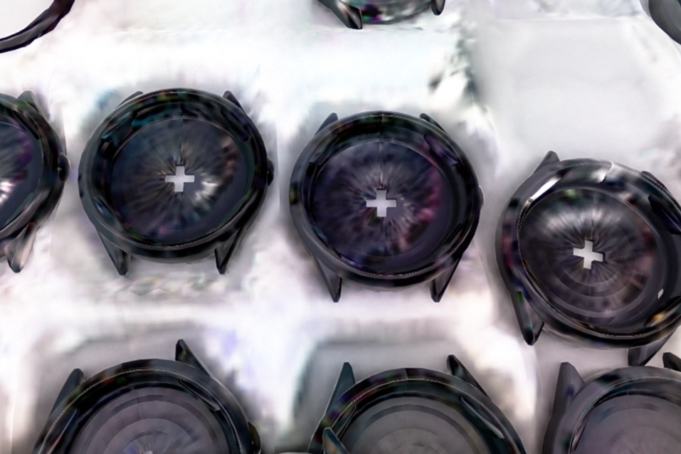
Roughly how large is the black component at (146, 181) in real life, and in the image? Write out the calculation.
Physical span ~ 4.7 cm
Opposite edges: (77, 182), (273, 180)
Span in the image = sqrt((273 - 77)**2 + (182 - 180)**2) = 196 px
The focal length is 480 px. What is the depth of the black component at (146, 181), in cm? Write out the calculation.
Depth = focal length * physical span / span in the image = 480 * 4.7 / 196 = 11.5 cm
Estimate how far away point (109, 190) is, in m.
0.12
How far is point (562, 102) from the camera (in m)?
0.13
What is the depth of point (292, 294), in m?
0.11
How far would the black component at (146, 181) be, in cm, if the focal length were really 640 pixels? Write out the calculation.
Depth = focal length * physical span / span in the image = 640 * 4.7 / 196 = 15.3 cm
